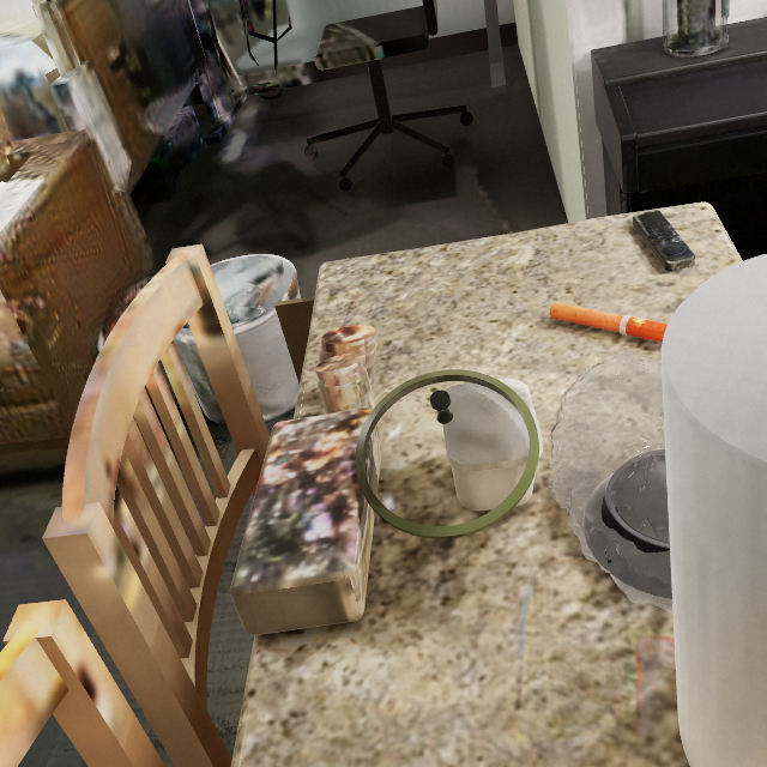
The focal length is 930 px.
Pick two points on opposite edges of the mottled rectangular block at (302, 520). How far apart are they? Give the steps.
Real span: about 10.1 cm
Edge pixels: (249, 514), (373, 528)
Span in pixels = sqrt((373 - 249)^2 + (528 - 514)^2) = 125 px
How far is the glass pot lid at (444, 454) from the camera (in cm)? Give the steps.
Real span: about 14.7 cm
Edge pixels: (359, 483), (535, 424)
Span in pixels = sqrt((535 - 359)^2 + (483 - 424)^2) = 186 px
Depth = focal length * real span / span in pixels = 930 * 14.7 / 186 = 73.5 cm
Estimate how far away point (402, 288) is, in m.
1.10
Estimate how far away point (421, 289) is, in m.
1.09
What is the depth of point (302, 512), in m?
0.74
